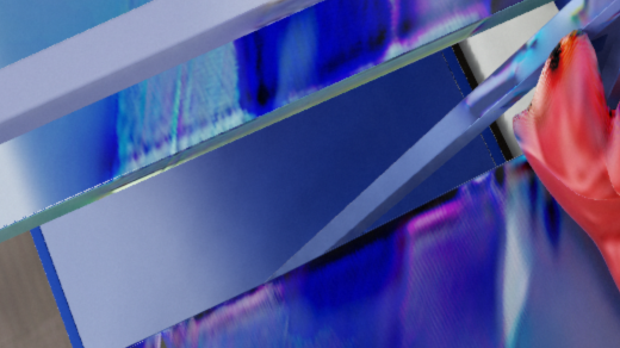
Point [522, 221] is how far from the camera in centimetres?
About 52.0 centimeters

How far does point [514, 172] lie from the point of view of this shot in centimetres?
About 52.5 centimeters

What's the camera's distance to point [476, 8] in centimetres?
About 54.7 centimeters

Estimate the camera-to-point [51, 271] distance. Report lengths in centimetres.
About 124.0 centimeters

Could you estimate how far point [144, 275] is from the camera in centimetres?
About 122.3 centimeters

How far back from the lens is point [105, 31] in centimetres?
About 30.6 centimeters

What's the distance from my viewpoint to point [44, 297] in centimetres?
About 133.9 centimeters

